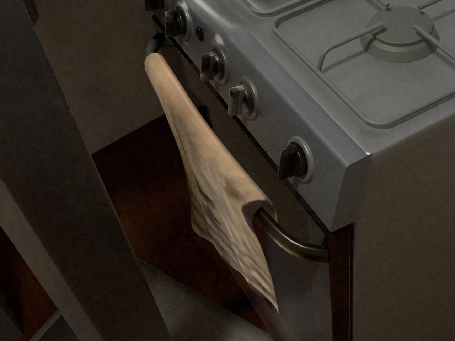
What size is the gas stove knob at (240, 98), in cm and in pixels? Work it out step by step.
Physical span ≈ 2.9 cm
Endpoints: (228, 100), (253, 97)
Apparent span = √((253 − 228)² + (100 − 97)²) = 25 px
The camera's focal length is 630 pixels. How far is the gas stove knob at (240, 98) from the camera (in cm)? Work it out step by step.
Distance from the camera = focal length × physical span ÷ apparent span = 630 × 2.9 ÷ 25 = 73.1 cm
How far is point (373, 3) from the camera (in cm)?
79.8
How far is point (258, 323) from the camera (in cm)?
151.8
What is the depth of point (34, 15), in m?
1.163
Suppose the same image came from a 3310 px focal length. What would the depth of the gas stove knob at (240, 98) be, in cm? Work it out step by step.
Distance from the camera = focal length × physical span ÷ apparent span = 3310 × 2.9 ÷ 25 = 384.0 cm
